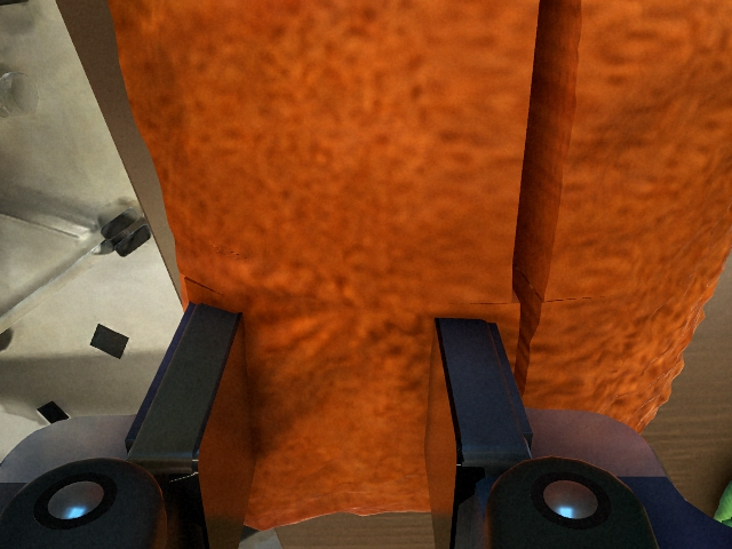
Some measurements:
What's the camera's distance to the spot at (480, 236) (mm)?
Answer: 74
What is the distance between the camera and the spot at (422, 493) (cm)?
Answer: 10.0
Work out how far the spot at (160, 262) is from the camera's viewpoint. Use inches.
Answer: 42.4
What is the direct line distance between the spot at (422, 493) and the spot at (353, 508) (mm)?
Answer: 11
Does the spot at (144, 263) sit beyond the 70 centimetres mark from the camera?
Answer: Yes.
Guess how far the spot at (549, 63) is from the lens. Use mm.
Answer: 71
